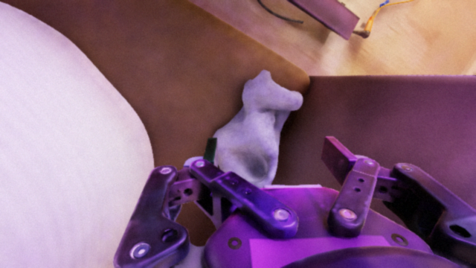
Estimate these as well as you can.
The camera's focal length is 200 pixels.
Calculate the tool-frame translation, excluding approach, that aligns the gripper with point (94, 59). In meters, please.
left 0.209 meters, up 0.059 meters
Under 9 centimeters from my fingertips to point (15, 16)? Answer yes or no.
no
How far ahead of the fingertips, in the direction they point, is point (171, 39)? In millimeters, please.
roughly 150 millimeters
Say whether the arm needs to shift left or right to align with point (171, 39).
left
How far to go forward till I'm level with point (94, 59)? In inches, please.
roughly 4.9 inches
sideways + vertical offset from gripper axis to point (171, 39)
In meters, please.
left 0.113 meters, up 0.083 meters
